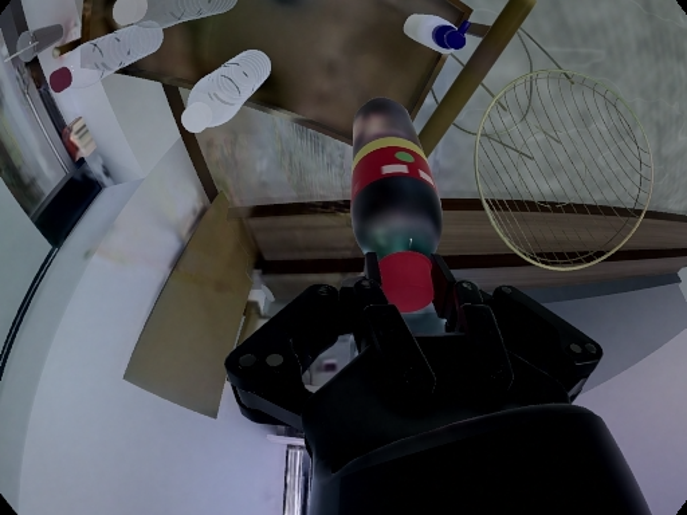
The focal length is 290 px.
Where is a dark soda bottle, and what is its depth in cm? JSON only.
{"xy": [411, 199], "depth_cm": 16.0}
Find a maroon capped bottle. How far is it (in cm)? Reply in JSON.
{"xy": [86, 66], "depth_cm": 19.3}
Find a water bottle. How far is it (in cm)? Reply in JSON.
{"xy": [224, 98], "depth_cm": 26.0}
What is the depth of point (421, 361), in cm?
7.5
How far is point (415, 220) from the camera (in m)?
0.16
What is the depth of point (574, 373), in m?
0.07
